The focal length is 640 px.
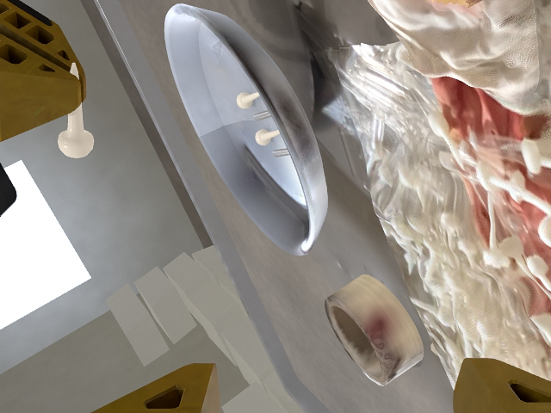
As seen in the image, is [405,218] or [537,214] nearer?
[537,214]

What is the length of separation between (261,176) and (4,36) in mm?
447

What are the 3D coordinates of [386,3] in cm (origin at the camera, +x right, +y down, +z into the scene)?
(5.1, -9.4, 29.5)

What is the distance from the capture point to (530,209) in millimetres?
313

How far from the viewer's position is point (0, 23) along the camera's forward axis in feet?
0.894

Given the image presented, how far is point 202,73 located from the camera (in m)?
0.678

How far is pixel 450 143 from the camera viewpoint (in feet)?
1.182

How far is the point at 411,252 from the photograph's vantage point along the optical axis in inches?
17.88

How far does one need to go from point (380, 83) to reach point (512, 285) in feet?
0.471

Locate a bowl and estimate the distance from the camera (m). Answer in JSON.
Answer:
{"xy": [225, 57], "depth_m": 0.630}

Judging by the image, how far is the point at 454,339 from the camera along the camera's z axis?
43.9 centimetres

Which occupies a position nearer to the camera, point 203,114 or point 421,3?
point 421,3

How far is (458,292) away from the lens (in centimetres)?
40.9

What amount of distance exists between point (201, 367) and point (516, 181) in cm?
25.2

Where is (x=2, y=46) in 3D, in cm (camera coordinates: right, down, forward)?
(-11.2, -6.6, 26.1)

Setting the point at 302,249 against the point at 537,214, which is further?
the point at 302,249

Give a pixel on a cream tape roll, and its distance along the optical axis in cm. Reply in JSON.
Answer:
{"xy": [386, 330], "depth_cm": 55.7}

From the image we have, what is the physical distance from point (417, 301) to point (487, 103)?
18.5cm

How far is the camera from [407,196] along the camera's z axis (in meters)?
0.418
